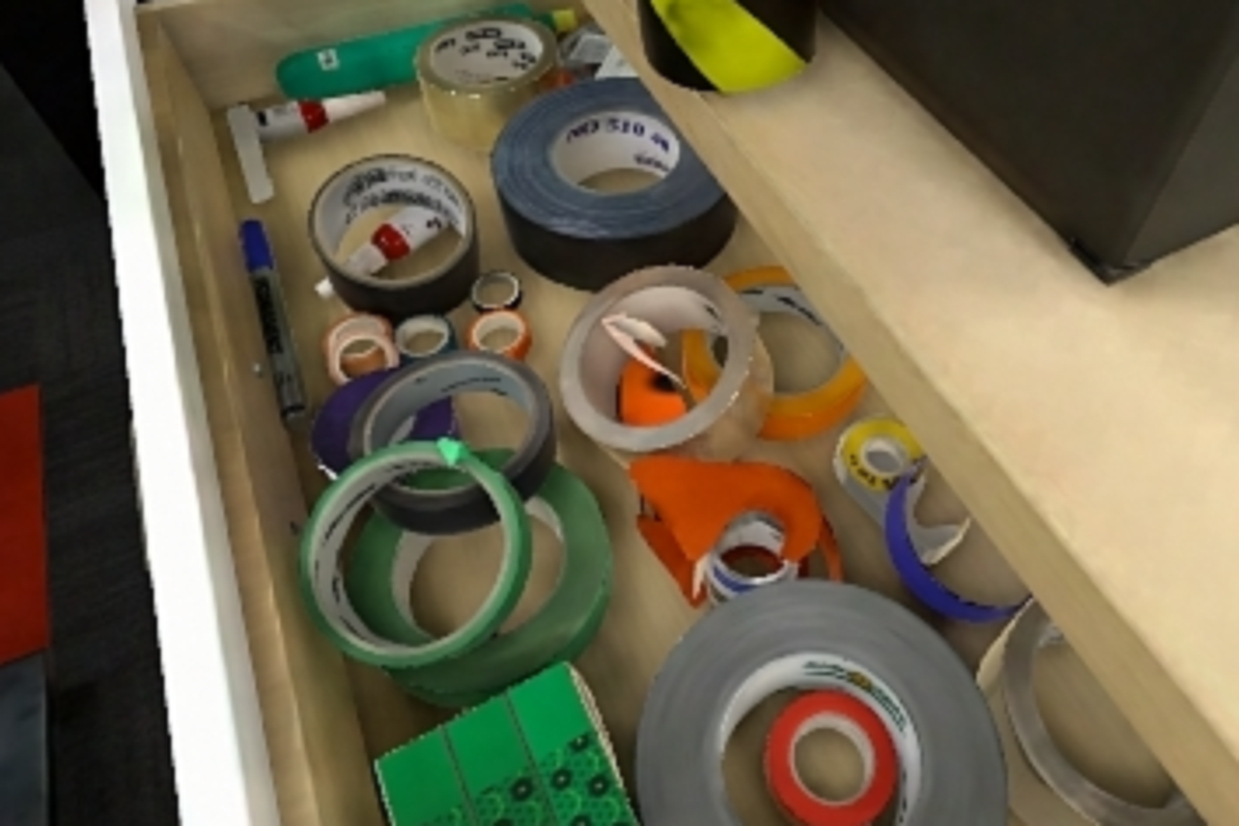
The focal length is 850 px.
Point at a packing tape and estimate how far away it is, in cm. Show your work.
Location: (642, 309)
Edges: (556, 373), (769, 358)
Span in pixels = sqrt((769 - 556)^2 + (373 - 358)^2) = 214 px
Physical span: about 10.7 cm
Depth = focal length * physical span / span in pixels = 850 * 10.7 / 214 = 42.5 cm
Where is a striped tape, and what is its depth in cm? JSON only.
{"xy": [733, 29], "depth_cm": 37.0}
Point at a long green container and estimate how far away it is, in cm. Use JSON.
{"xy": [351, 61], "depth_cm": 61.3}
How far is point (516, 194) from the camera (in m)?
0.508
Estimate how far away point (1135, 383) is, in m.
0.300
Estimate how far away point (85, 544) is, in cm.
117.9
